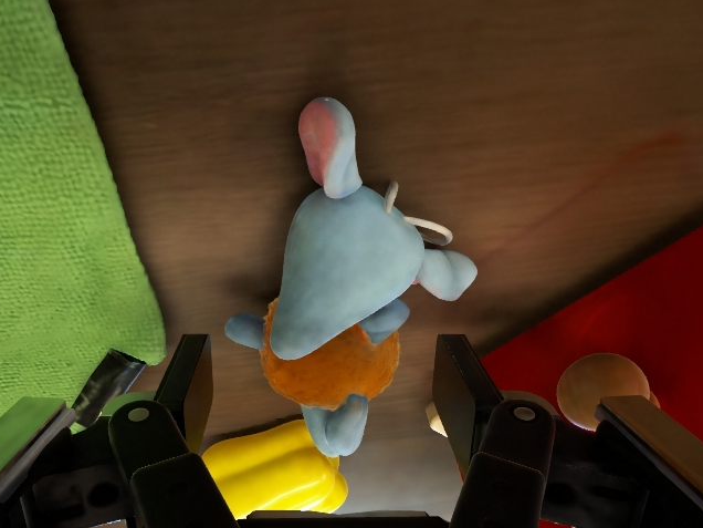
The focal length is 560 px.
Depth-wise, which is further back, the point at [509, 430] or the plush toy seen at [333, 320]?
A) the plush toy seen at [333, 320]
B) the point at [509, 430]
A
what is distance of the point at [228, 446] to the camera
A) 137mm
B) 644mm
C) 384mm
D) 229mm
D
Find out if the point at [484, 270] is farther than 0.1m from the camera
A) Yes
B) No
A
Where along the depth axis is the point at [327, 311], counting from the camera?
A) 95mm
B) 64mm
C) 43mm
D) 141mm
D
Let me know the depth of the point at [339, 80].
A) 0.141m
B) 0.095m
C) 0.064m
A
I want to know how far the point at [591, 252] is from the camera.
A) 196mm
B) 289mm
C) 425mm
A
